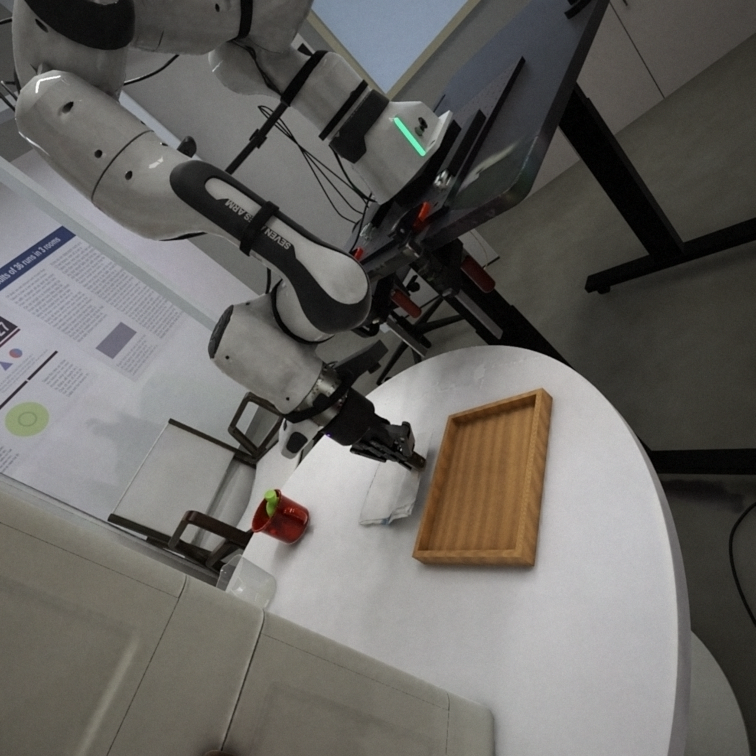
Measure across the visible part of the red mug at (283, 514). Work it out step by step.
Physical span ≈ 7.9 cm
Opposite edges: (270, 536), (292, 500)
Span in the image = √((292 - 270)² + (536 - 500)²) = 42 px
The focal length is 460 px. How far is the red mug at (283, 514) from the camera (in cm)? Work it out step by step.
Distance from the camera = focal length · physical span / span in the image = 460 · 7.9 / 42 = 86.5 cm
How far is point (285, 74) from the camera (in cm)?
75.8
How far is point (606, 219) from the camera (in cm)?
210.7
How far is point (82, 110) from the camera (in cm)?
47.5
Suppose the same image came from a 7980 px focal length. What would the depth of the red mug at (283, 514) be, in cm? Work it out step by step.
Distance from the camera = focal length · physical span / span in the image = 7980 · 7.9 / 42 = 1501.0 cm
